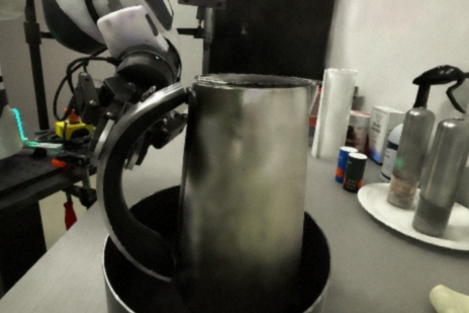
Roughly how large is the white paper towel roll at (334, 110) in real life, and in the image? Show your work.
Actual span ~ 27.9 cm
Edges: (326, 159), (341, 69)
Apparent span = sqrt((341 - 326)**2 + (159 - 69)**2) = 91 px
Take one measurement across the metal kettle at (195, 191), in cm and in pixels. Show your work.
Actual span ~ 19.0 cm
Edges: (96, 182), (305, 203)
Apparent span = sqrt((305 - 96)**2 + (203 - 182)**2) = 210 px
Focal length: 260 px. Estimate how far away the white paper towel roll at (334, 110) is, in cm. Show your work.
Distance from the camera = focal length * actual span / apparent span = 260 * 27.9 / 91 = 79.7 cm
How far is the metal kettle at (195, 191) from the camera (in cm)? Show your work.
Distance from the camera = focal length * actual span / apparent span = 260 * 19.0 / 210 = 23.5 cm
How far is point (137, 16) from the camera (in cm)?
33.0
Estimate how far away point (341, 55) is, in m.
1.301
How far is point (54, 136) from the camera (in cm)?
74.4
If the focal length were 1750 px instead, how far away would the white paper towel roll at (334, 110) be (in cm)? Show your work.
Distance from the camera = focal length * actual span / apparent span = 1750 * 27.9 / 91 = 536.5 cm
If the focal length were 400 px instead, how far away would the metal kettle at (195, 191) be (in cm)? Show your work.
Distance from the camera = focal length * actual span / apparent span = 400 * 19.0 / 210 = 36.2 cm
